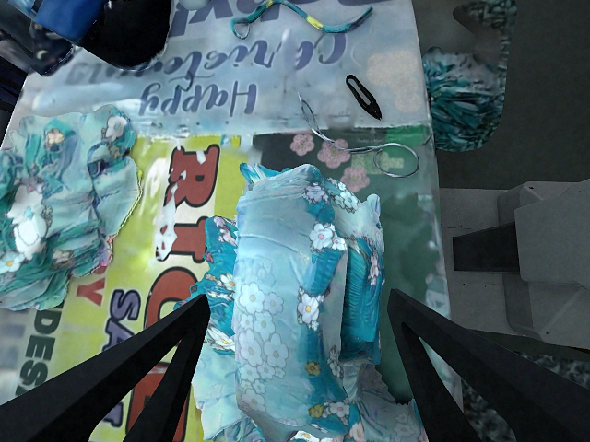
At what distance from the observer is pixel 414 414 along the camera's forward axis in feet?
0.856

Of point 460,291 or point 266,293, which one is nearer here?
point 266,293

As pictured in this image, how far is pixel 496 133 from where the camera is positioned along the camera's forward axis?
1.097 metres

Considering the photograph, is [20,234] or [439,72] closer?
[20,234]

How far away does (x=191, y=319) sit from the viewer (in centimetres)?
9.2

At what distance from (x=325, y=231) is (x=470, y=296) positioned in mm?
854

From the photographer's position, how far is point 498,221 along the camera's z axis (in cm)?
79.1

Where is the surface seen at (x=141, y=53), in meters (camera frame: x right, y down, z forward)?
(-0.327, -0.357, 0.468)

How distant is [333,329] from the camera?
0.166 m

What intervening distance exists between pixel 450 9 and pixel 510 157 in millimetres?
974

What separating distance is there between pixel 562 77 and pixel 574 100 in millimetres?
138

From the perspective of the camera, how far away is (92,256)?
0.403 metres

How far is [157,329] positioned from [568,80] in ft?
6.180

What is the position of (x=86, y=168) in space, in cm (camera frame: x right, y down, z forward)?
(-36.8, -9.2, 38.7)

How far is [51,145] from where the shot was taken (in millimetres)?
373

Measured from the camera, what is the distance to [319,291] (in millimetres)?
168

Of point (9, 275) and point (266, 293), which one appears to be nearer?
point (266, 293)
